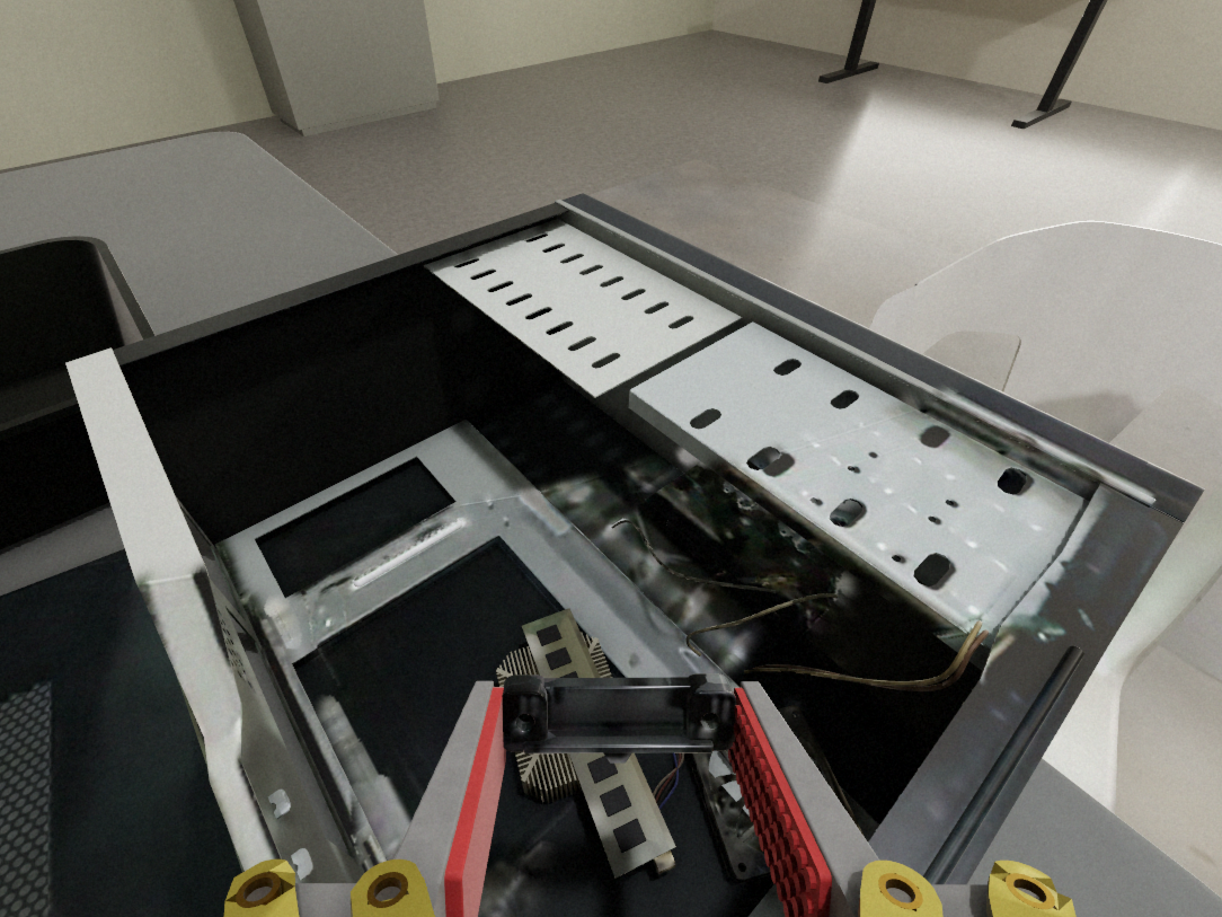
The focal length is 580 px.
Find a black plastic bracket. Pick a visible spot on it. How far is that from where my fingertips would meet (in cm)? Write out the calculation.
Where the fingertips would meet: pixel (616, 716), depth ≈ 15.7 cm
Black plastic bracket: pixel (670, 708), depth ≈ 15.2 cm
Forward = object depth - fingertip depth = 15.2 - 15.7 = -0.5 cm
Right of the fingertips ≈ 1.4 cm
Down from the fingertips ≈ -0.4 cm
Total distance = sqrt(forward^2 + right^2 + down^2) = sqrt((-0.5)^2 + 1.4^2 + (-0.4)^2) = 1.5 cm
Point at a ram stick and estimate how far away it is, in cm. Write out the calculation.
Pixel: (618, 814)
Opposite edges: (591, 816), (652, 793)
Size in pixels = sqrt((652 - 591)^2 + (816 - 793)^2) = 65 px
Physical size ≈ 3.2 cm
Depth = focal length * physical size / size in pixels = 580 * 3.2 / 65 = 28.6 cm
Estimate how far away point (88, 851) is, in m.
0.291
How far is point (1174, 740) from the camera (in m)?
1.015
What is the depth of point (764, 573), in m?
0.343
